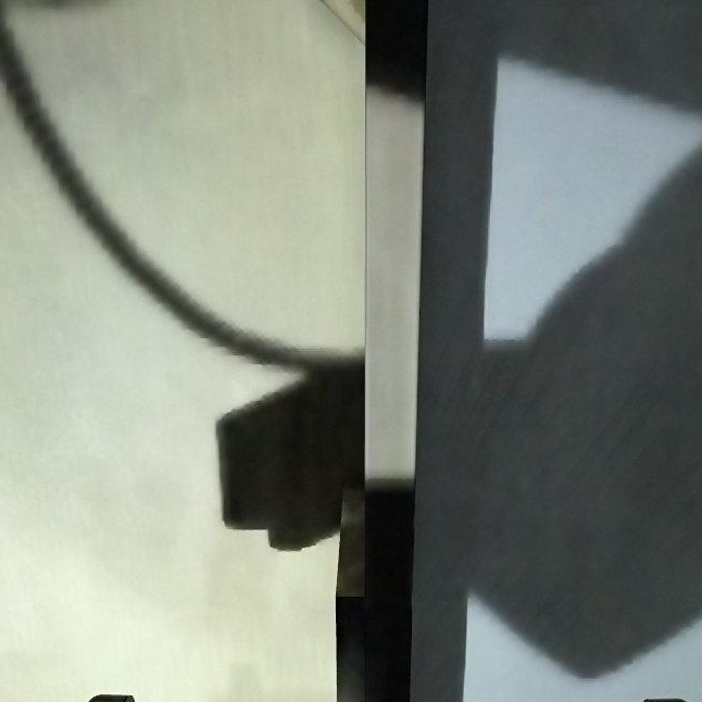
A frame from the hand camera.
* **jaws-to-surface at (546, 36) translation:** Right by 0.035 meters / up by 0.122 meters / forward by 0.055 meters.
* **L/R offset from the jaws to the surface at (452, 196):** Right by 0.016 meters.
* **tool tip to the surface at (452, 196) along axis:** 0.055 meters.
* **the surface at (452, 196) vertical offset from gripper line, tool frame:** Up by 0.089 meters.
